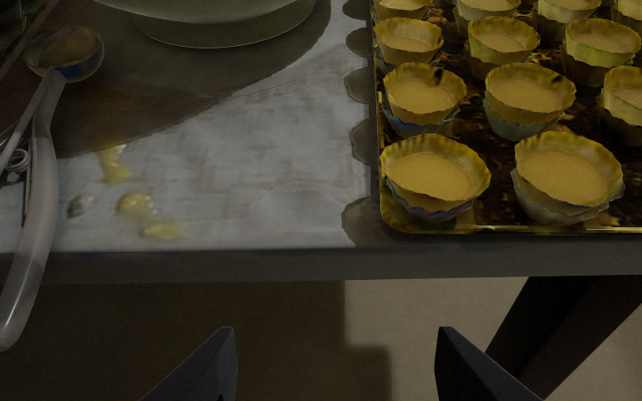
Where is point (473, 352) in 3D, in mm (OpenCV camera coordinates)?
(30, 30, 89)

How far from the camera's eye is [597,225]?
0.616ft

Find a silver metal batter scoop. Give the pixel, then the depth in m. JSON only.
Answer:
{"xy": [53, 60], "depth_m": 0.282}

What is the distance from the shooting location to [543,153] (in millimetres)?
193

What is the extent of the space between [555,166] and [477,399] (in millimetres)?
138

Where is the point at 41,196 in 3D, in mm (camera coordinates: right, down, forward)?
(-122, -2, 197)

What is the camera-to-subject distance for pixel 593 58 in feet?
0.799

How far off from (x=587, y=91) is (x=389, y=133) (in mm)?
120

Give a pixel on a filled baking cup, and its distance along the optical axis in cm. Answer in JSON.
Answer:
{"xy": [413, 167], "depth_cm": 19.0}

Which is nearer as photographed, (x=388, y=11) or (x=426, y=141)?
(x=426, y=141)

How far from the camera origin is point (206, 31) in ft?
0.992

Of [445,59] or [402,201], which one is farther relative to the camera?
[445,59]

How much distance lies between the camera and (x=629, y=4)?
0.277 meters

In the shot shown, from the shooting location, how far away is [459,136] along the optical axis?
22.9 centimetres

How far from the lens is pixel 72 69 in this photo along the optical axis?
0.848ft

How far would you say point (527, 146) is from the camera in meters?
0.191

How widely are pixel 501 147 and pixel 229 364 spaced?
176 mm

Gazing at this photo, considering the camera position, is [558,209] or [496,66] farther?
[496,66]

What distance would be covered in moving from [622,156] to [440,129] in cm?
8.8
